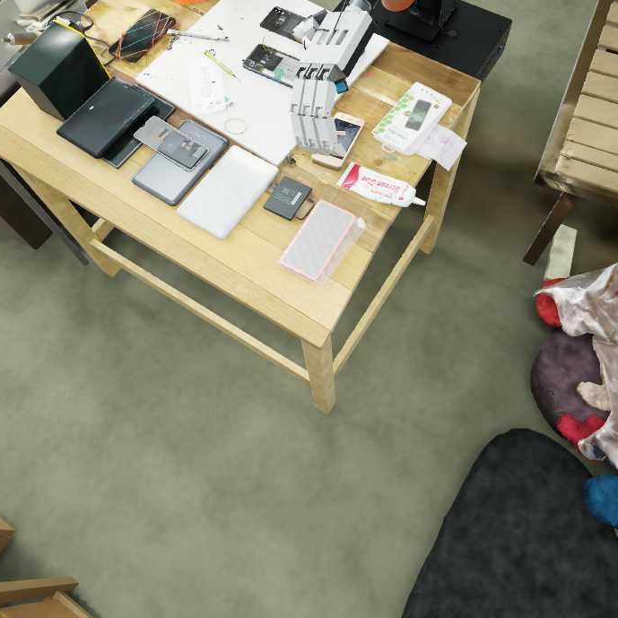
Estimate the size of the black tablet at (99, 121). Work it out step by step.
True span ~ 18.3 cm
Edge pixels: (75, 146), (134, 87)
Span in the image = sqrt((134 - 75)**2 + (146 - 87)**2) = 83 px
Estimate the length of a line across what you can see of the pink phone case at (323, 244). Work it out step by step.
True span ~ 10.5 cm
Edge pixels: (299, 228), (343, 258)
Span in the image = sqrt((343 - 299)**2 + (258 - 228)**2) = 53 px
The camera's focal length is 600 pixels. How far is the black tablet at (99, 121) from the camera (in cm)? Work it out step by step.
Distance from the camera = focal length * true span / span in the image = 600 * 18.3 / 83 = 132.3 cm
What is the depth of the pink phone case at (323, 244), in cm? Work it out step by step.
Distance from the camera = focal length * true span / span in the image = 600 * 10.5 / 53 = 118.9 cm
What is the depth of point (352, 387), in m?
1.778
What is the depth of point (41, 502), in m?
1.687
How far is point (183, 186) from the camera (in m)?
1.201
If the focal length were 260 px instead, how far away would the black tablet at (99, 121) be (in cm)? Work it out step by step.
Distance from the camera = focal length * true span / span in the image = 260 * 18.3 / 83 = 57.3 cm
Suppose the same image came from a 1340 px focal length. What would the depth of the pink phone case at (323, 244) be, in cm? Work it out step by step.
Distance from the camera = focal length * true span / span in the image = 1340 * 10.5 / 53 = 265.5 cm
